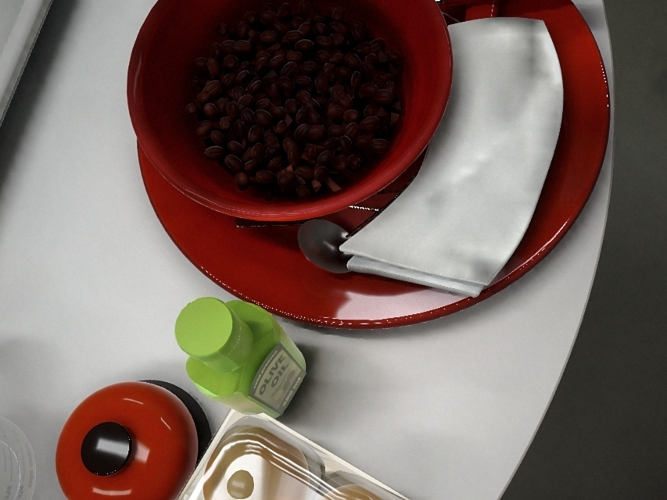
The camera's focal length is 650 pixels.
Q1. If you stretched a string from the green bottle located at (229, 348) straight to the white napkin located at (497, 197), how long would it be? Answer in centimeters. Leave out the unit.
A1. 15.5

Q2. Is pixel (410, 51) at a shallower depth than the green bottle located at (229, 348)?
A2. nope

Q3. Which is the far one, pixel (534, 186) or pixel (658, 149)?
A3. pixel (658, 149)

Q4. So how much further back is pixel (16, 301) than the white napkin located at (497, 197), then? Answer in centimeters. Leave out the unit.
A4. 5.3

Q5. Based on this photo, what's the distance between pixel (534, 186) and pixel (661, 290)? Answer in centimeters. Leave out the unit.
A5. 86.6

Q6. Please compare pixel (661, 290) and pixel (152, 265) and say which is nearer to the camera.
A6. pixel (152, 265)

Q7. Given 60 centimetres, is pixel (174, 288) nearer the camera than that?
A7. yep

